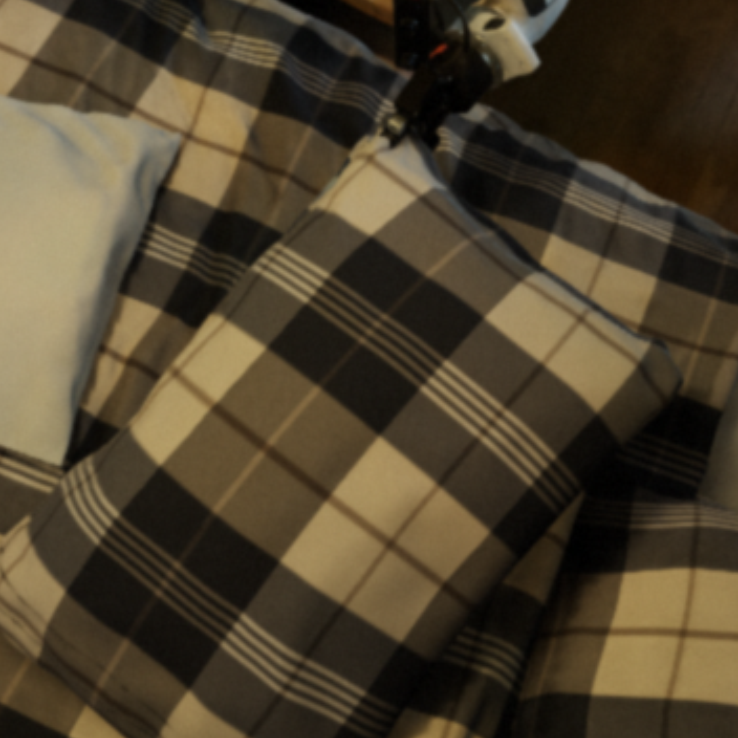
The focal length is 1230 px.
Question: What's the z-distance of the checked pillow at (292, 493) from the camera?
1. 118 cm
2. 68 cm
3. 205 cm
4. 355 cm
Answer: 1

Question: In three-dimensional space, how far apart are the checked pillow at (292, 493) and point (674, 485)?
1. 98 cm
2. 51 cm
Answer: 2

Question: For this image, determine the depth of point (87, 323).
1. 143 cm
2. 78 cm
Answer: 1

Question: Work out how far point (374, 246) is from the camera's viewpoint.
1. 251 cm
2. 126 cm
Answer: 2

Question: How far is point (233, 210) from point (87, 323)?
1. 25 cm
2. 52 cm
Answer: 1

